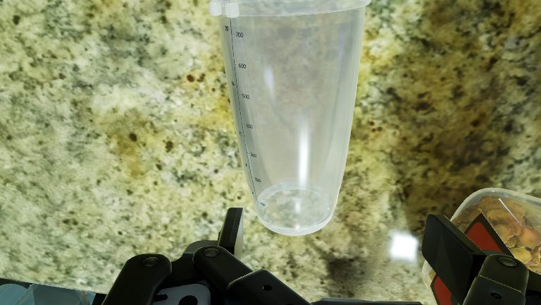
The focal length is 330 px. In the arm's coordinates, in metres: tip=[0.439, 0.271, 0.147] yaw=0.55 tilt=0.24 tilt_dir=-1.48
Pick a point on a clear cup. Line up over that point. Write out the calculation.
Clear cup: pixel (294, 49)
Going straight down, the gripper lands at: (326, 163)
Offset right in the image: about -0.023 m
Offset up in the image: about 0.077 m
Image right, in the arm's axes = (cos(yaw), sin(yaw)) = (cos(0.55), sin(0.55)) = (0.853, 0.523)
Image up, in the arm's axes = (-sin(yaw), cos(yaw)) = (-0.523, 0.853)
Move = offset right * image right + offset up * image up = -0.023 * (0.853, 0.523) + 0.077 * (-0.523, 0.853) = (-0.060, 0.054) m
Goal = tip + move = (0.439, 0.271) + (-0.060, 0.054) = (0.379, 0.325) m
Length of the move = sqrt((-0.060)^2 + 0.054^2) = 0.081 m
Lined up before the move (within 0.02 m)? 0.081 >= 0.02, so no
